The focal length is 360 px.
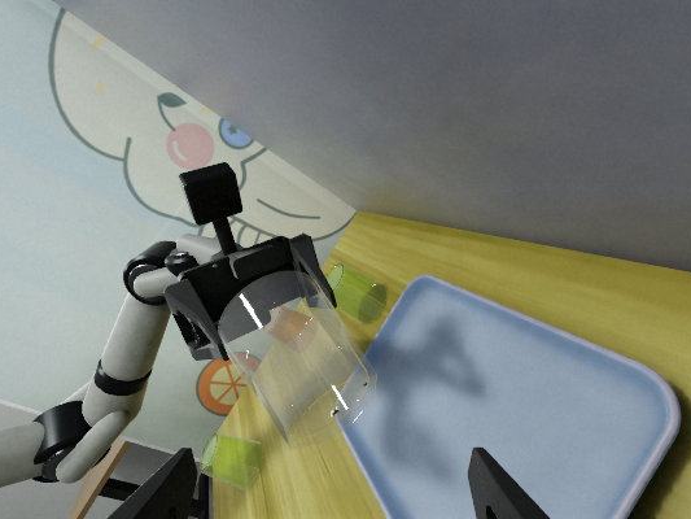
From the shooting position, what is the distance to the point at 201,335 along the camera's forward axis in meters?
0.286

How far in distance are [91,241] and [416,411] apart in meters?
0.635

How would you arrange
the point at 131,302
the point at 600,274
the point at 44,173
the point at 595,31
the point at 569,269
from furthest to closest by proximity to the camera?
the point at 44,173 → the point at 131,302 → the point at 569,269 → the point at 600,274 → the point at 595,31

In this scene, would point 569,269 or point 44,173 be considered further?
point 44,173

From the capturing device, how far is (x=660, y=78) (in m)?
0.133

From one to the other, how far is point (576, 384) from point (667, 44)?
22.7 centimetres

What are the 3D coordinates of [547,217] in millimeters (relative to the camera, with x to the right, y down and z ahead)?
(167, -35, 296)

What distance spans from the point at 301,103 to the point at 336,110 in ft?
0.177

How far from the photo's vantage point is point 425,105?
0.792 ft

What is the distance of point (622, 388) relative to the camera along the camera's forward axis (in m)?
0.241

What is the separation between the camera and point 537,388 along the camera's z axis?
0.286 metres

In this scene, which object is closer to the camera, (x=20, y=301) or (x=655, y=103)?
(x=655, y=103)

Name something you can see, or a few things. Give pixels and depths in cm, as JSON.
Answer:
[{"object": "green glass cup", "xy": [226, 463], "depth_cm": 54.9}, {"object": "clear glass cup", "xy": [328, 388], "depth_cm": 19.2}]

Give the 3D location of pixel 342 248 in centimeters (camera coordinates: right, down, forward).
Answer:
(-0.4, -2.3, 75.8)

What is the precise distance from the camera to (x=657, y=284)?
0.848 ft

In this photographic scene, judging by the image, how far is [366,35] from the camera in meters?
0.207

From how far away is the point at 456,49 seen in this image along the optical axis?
0.583 feet

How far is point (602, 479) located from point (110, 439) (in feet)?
1.736
